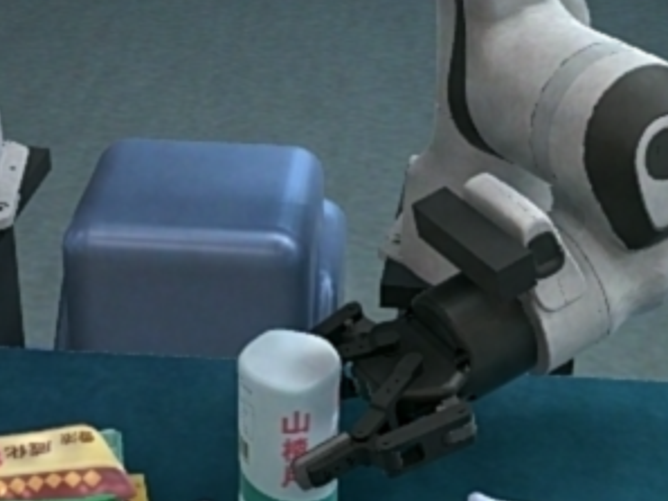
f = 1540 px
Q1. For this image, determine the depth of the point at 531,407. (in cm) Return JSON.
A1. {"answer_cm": 109.6}

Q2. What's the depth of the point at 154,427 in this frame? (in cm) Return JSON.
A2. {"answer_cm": 106.4}

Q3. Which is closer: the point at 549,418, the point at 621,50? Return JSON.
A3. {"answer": "point at 621,50"}

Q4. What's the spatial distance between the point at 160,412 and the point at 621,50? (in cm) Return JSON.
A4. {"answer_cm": 40.4}

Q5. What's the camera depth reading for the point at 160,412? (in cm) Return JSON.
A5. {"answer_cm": 108.1}

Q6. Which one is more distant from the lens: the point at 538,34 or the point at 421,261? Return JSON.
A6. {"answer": "point at 421,261"}

